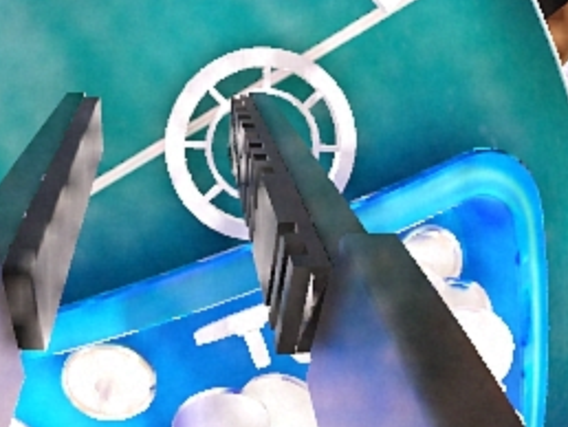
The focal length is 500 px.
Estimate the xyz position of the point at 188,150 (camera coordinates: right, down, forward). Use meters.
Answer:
(-0.029, -0.019, 0.149)

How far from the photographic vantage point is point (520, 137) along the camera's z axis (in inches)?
6.88

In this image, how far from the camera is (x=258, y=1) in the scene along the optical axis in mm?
141

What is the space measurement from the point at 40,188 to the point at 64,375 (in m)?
0.120

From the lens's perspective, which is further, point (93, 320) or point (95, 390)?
point (95, 390)

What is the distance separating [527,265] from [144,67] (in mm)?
141

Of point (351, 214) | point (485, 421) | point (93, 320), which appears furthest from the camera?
point (93, 320)

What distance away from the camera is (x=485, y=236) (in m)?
0.168

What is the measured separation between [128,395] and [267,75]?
0.115 m

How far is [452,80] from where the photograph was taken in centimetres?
16.2

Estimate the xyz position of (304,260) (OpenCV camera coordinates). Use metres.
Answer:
(0.002, 0.005, 0.049)

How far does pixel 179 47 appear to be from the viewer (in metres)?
0.139

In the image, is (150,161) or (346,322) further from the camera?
(150,161)

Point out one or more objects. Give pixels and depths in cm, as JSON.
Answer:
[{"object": "white grille ring", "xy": [208, 73], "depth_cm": 14.0}]

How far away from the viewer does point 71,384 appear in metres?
0.155

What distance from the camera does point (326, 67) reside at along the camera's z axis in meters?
0.151

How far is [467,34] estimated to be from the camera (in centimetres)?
15.9

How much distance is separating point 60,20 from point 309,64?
76 mm
